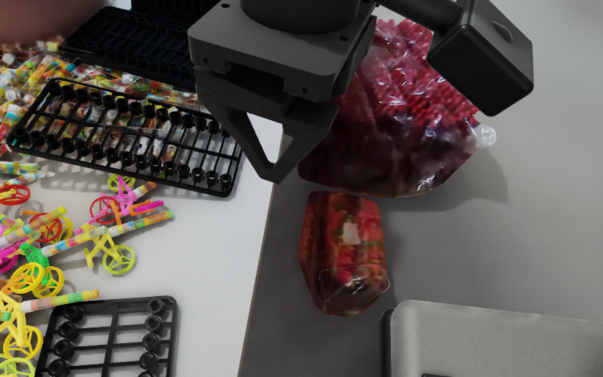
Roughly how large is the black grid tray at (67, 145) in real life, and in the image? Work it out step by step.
Physical size ≈ 23.1 cm
Opposite edges: (26, 112), (241, 159)
Size in the image = sqrt((241 - 26)^2 + (159 - 112)^2) = 220 px
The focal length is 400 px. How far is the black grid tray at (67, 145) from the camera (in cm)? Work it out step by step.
Depth = focal length * physical size / size in the image = 400 * 23.1 / 220 = 42.0 cm
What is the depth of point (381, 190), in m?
1.036
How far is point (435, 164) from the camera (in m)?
1.008
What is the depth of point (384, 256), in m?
0.940
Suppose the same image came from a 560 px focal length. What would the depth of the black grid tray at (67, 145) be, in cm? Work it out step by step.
Depth = focal length * physical size / size in the image = 560 * 23.1 / 220 = 58.8 cm
